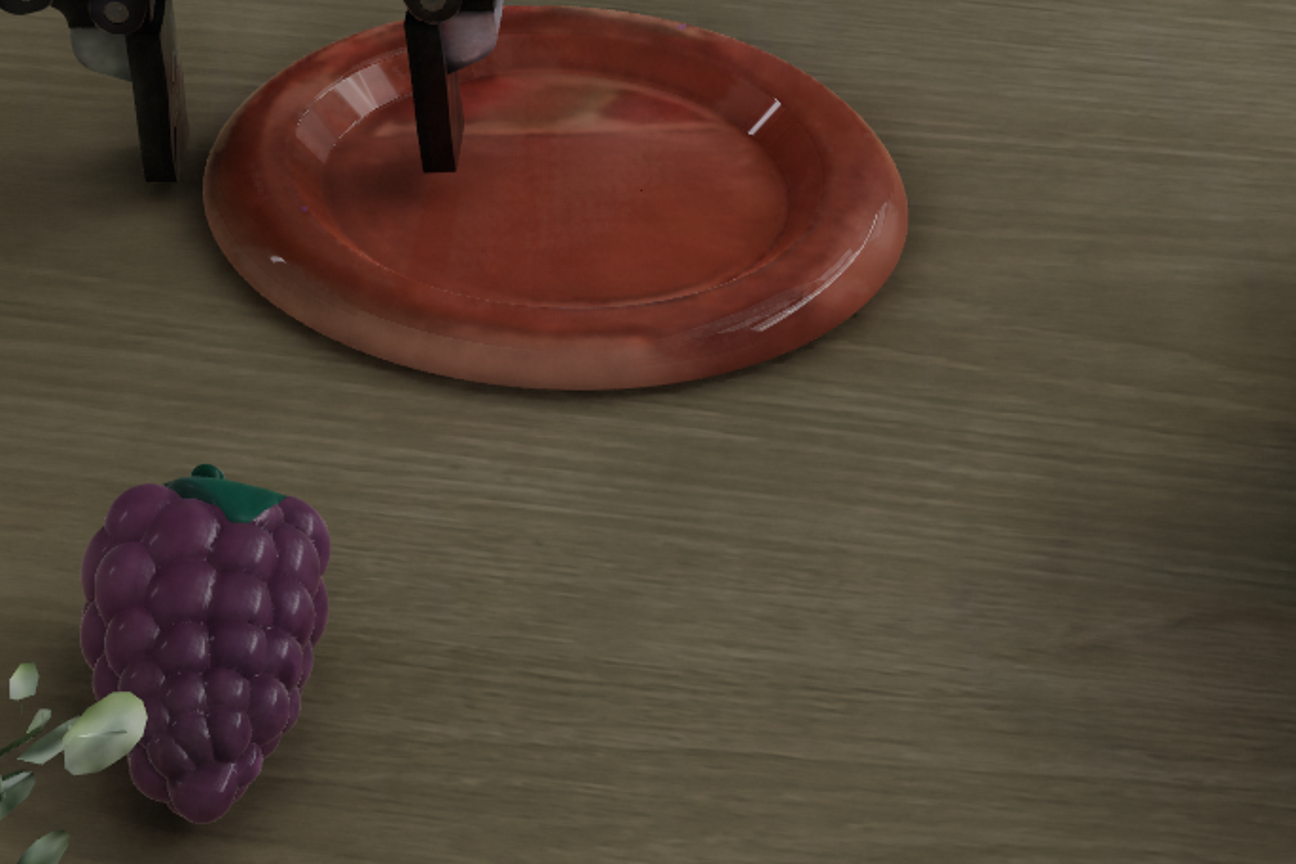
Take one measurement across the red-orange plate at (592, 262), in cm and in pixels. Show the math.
Actual size ≈ 14.7 cm
Edges: (203, 198), (905, 198)
Apparent size = 905 - 203 = 702 px
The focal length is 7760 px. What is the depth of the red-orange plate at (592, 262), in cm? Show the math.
Depth = focal length × actual size / apparent size = 7760 × 14.7 / 702 = 162.5 cm
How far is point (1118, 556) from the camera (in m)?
1.531
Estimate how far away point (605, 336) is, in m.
1.572
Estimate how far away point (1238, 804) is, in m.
1.464
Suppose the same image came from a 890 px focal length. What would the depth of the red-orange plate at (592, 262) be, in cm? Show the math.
Depth = focal length × actual size / apparent size = 890 × 14.7 / 702 = 18.6 cm
